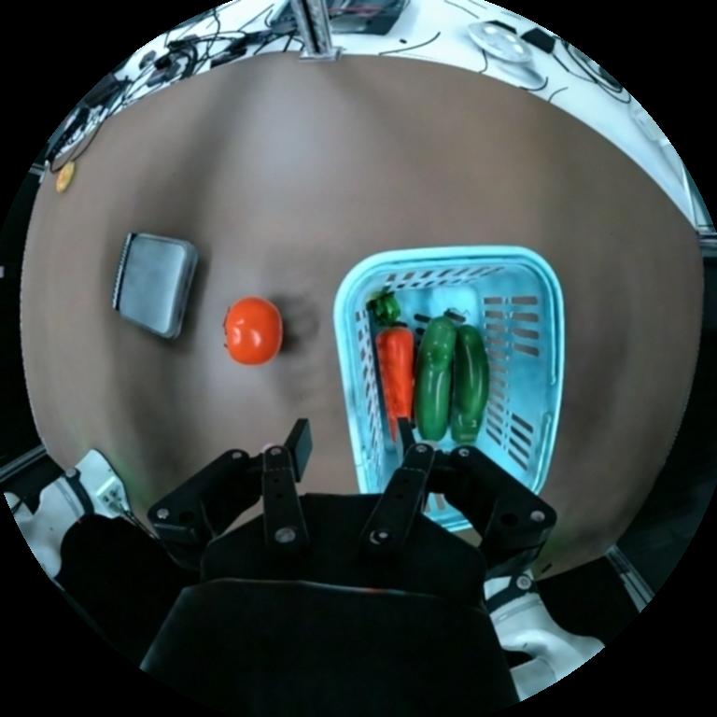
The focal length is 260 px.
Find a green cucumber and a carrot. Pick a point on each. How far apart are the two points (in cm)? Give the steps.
Green cucumber: pixel (468, 360), depth ≈ 30.1 cm
Carrot: pixel (398, 398), depth ≈ 31.7 cm
Difference across the image ≈ 9.7 cm
Depth difference = 31.7 - 30.1 = 1.6 cm
Total distance = √(difference across the image² + depth difference²) = √(9.7² + 1.6²) = 9.8 cm
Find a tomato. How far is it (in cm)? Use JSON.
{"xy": [246, 324], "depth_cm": 25.5}
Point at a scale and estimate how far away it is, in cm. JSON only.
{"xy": [161, 295], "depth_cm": 30.1}
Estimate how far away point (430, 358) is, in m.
0.301
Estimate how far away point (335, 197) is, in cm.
30.6
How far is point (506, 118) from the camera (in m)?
0.257
